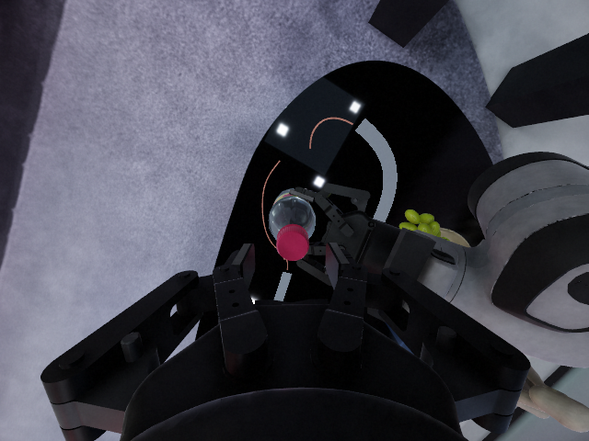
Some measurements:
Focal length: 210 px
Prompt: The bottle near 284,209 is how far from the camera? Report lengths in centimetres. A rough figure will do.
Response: 24 centimetres

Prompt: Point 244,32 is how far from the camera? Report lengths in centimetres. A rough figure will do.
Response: 66 centimetres

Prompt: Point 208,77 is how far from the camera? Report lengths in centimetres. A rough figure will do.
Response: 69 centimetres

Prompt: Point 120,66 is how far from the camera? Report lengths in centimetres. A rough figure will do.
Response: 67 centimetres

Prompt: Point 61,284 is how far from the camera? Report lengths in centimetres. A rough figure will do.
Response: 86 centimetres

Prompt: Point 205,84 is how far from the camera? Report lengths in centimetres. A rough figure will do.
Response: 69 centimetres

